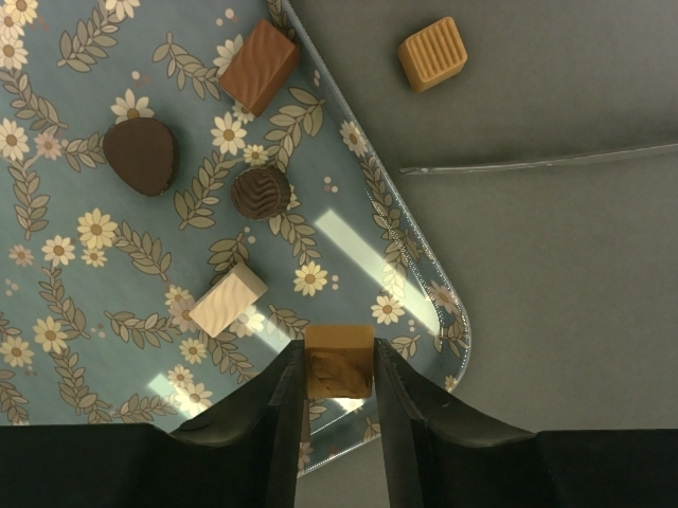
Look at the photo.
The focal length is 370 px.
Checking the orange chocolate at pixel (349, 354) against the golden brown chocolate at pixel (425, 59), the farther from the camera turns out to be the golden brown chocolate.
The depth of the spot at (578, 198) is 192 millimetres.
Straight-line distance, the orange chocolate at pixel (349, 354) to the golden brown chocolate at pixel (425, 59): 129 millimetres.
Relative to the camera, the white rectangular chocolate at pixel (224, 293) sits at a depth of 185 millimetres.
